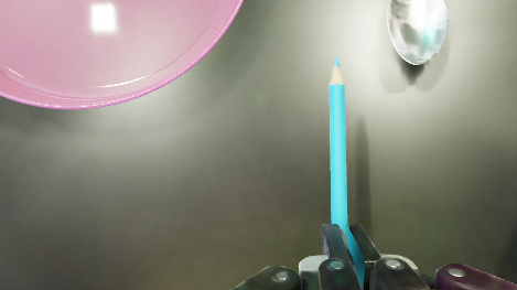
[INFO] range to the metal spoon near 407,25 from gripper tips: 13 centimeters
